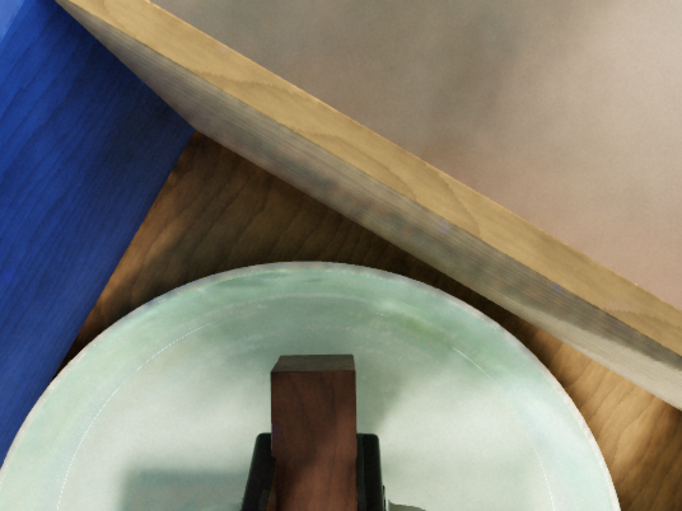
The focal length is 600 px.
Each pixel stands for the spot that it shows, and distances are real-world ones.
Say how far the point at x=596, y=240 is from the point at x=575, y=365.
Answer:
My estimate is 4.1 centimetres.
What's the depth of the point at x=14, y=409 in this frame?
Answer:
The camera is 17.4 centimetres from the point at x=14, y=409.
Need depth of the point at x=456, y=286 from the camera.
Answer:
Approximately 19.2 centimetres.
Distance of the point at x=596, y=240 from the lens?
Answer:
Its depth is about 19.9 centimetres.
Judging by depth only, is the point at x=612, y=505 nearer to the viewer than the point at x=639, y=247? (Y/N)
Answer:
Y
How much distance separates the camera from the point at x=396, y=430?
Answer:
The depth is 18.7 centimetres.
Estimate the distance between the camera and the point at x=575, y=365.
Answer:
I'd estimate 19.3 centimetres.
